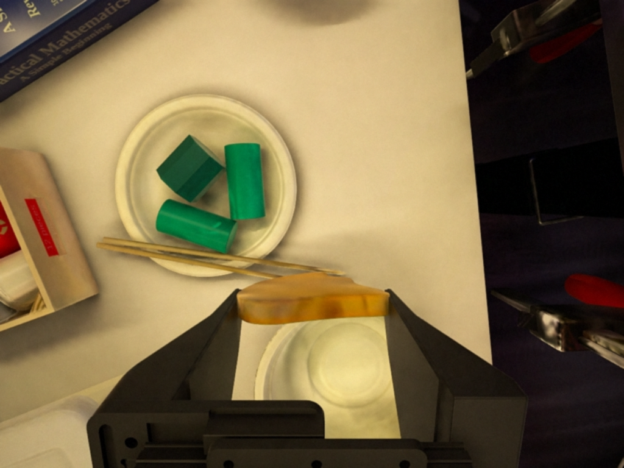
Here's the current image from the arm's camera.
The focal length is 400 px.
How far away from the viewer does the point at column 378, row 245 sit? (Unit: mm) Tell me briefly.
Answer:
350 millimetres.
Work out how far the green block at column 196, row 158 is from the camera's viewpoint. (Unit: mm) Answer in a sentence.
Answer:
I'd estimate 305 millimetres.
How far away from the viewer does the wooden box at column 56, row 242 sit? (Unit: mm) Answer in a sentence.
Answer:
The wooden box at column 56, row 242 sits about 323 millimetres away.
